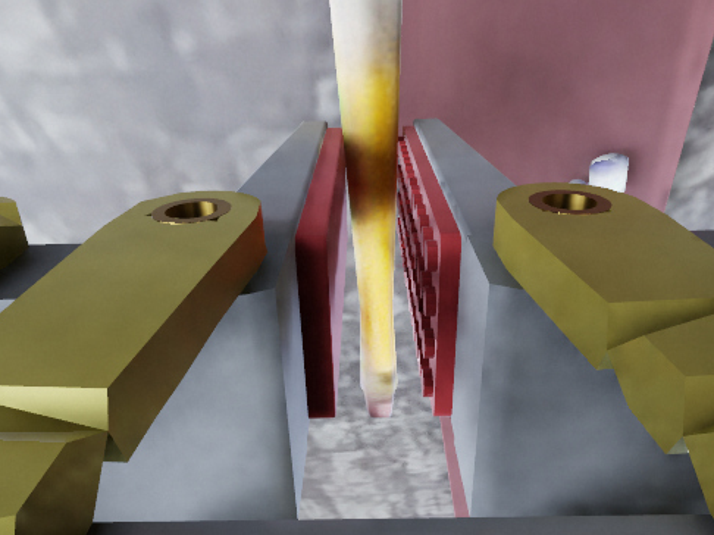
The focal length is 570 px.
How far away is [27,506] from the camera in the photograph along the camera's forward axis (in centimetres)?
1.8

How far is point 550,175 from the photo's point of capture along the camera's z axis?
5.64 inches

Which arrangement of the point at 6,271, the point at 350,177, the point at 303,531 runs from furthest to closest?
the point at 350,177 → the point at 6,271 → the point at 303,531

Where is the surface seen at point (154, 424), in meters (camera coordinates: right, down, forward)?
(-0.016, 0.013, 0.045)

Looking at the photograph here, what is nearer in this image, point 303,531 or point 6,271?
point 303,531

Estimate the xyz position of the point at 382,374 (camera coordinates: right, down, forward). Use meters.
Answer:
(0.007, 0.029, 0.153)

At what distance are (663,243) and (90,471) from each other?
3.4 cm

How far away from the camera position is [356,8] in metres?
0.082

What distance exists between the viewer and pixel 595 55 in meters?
0.121

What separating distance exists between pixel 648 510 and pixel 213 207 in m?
0.045

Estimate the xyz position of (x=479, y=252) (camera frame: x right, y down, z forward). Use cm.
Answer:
(1.0, -0.1, 4.6)

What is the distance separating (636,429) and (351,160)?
0.228 feet

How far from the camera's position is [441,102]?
0.127 metres

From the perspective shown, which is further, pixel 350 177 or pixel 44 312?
pixel 350 177

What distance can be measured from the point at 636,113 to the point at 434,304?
10.2 cm

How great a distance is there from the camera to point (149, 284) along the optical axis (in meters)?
0.032

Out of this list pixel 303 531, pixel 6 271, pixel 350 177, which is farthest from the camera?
pixel 350 177

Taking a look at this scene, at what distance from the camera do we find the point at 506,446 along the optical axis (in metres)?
0.046

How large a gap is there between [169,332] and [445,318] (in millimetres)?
33

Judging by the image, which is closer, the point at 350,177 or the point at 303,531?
the point at 303,531

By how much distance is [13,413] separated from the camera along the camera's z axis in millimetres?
23

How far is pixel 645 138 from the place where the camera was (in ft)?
0.448

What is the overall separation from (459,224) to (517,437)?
0.066ft
